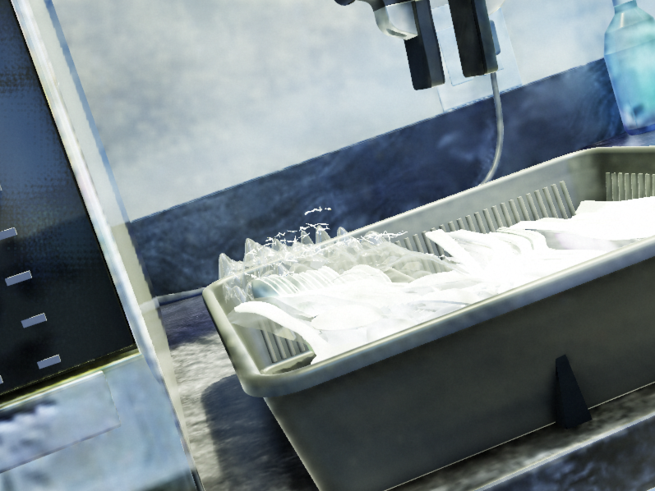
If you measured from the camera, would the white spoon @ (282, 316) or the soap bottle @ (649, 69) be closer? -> the white spoon
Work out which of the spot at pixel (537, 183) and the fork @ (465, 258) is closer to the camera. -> the fork @ (465, 258)
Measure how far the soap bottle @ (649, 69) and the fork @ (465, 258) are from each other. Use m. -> ~0.621 m
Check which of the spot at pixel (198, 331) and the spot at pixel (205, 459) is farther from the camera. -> the spot at pixel (198, 331)
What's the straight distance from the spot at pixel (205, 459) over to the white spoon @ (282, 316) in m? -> ~0.099 m
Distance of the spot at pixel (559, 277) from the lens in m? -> ~0.311 m
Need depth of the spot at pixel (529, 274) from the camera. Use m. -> ~0.426 m
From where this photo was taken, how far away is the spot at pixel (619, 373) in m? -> ~0.341 m
